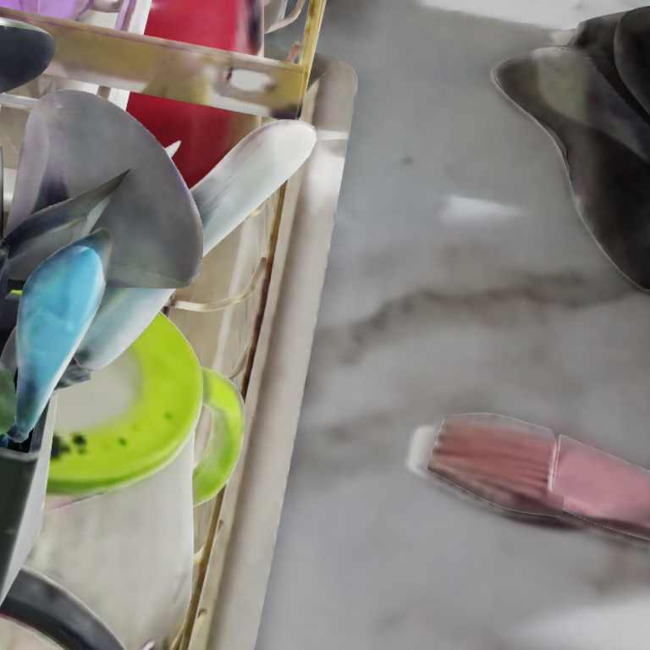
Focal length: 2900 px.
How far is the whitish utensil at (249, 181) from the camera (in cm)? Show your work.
True size ≈ 1.2 cm
Opposite edges: (225, 155), (265, 198)
Size in the image = √((265 − 225)² + (198 − 155)²) = 59 px
Distance = focal length × true size / size in the image = 2900 × 1.2 / 59 = 59.0 cm
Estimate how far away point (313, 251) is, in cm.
101.4
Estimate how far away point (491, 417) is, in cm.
97.8
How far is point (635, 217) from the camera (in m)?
1.072
